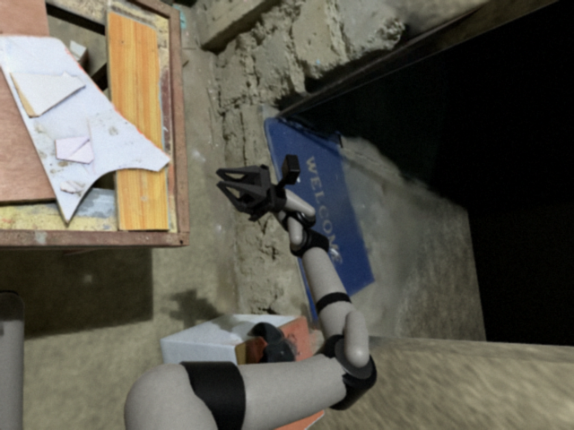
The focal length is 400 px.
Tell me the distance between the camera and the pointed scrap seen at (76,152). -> I'd say 27.8 inches.
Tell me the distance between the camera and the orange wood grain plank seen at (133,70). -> I'd say 32.5 inches.
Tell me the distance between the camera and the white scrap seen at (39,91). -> I'd say 26.6 inches.
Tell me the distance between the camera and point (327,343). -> I'd say 22.3 inches.
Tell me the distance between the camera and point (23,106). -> I'd say 25.9 inches.
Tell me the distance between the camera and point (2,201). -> I'd say 24.4 inches.
